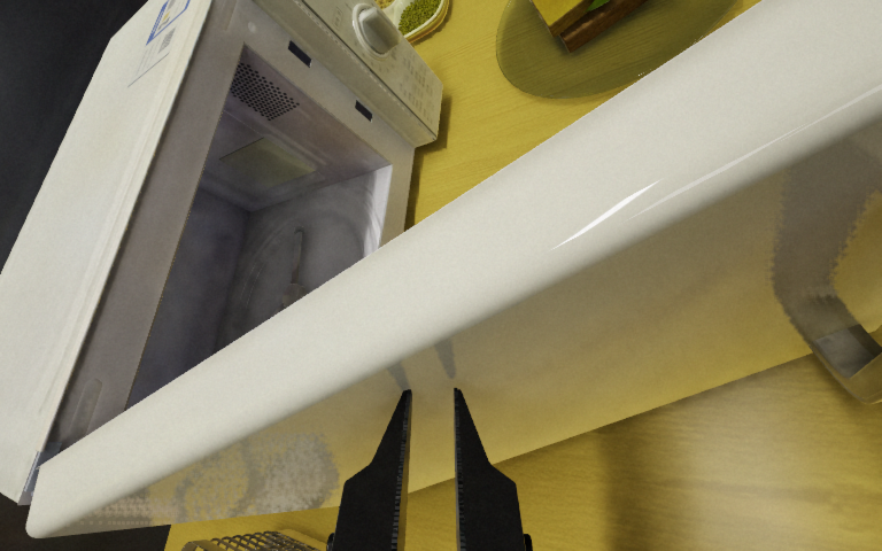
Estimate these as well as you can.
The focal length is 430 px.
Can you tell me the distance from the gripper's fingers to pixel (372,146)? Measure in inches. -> 13.8in.
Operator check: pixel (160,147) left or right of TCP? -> Left.
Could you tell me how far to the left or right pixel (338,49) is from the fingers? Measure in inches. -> 3.4in left.
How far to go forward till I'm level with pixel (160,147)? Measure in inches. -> 6.8in.
